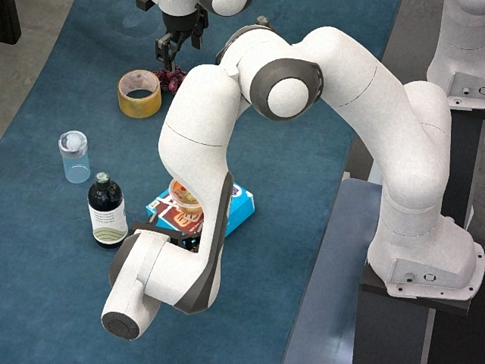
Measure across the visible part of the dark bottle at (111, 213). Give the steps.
Real span ≈ 6.5 cm
Edges: (90, 217), (124, 212)
Apparent span = √((124 - 90)² + (217 - 212)²) = 34 px
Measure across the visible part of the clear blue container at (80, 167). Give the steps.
Real span ≈ 5.1 cm
Edges: (64, 170), (89, 166)
Apparent span = √((89 - 64)² + (170 - 166)²) = 25 px
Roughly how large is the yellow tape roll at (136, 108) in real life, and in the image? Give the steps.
Real span ≈ 10.6 cm
Edges: (136, 69), (141, 118)
Apparent span = √((141 - 136)² + (118 - 69)²) = 49 px
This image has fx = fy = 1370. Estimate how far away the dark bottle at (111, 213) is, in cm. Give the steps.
Depth = focal length · real span / apparent span = 1370 · 6.5 / 34 = 261.9 cm
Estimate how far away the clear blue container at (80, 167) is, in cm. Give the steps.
Depth = focal length · real span / apparent span = 1370 · 5.1 / 25 = 279.5 cm
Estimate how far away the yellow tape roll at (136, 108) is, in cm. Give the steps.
Depth = focal length · real span / apparent span = 1370 · 10.6 / 49 = 296.4 cm
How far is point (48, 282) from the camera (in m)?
2.646
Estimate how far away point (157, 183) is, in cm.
279.8
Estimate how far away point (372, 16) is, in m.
3.096
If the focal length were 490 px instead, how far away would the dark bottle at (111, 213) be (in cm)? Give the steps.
Depth = focal length · real span / apparent span = 490 · 6.5 / 34 = 93.7 cm
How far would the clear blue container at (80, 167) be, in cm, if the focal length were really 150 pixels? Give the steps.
Depth = focal length · real span / apparent span = 150 · 5.1 / 25 = 30.6 cm
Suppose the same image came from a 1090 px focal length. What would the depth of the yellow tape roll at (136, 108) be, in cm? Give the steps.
Depth = focal length · real span / apparent span = 1090 · 10.6 / 49 = 235.8 cm
